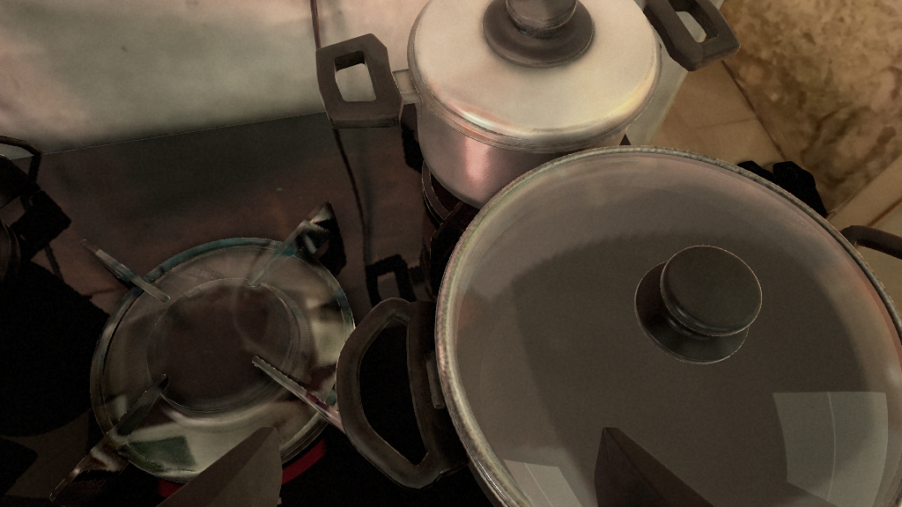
Can you confirm the jaws are lined up with the black pot seen at (444, 444) to within 4.7 cm?
1: Yes
2: No
Answer:
2
Would a 8.6 cm advance of the TCP along its approach vector fall short of the burner grate seen at (98, 467)?
1: No
2: Yes
Answer:
2
In the wrist camera, up or down from the end effector centerline, how far is the burner grate seen at (98, 467)?
1: up 18.7 cm
2: down 18.7 cm
Answer:
2
The silver pot lid seen at (509, 59) relative to the end effector axis, up/down, as seen from the wrist camera?
1: up 4.3 cm
2: down 4.3 cm
Answer:
1
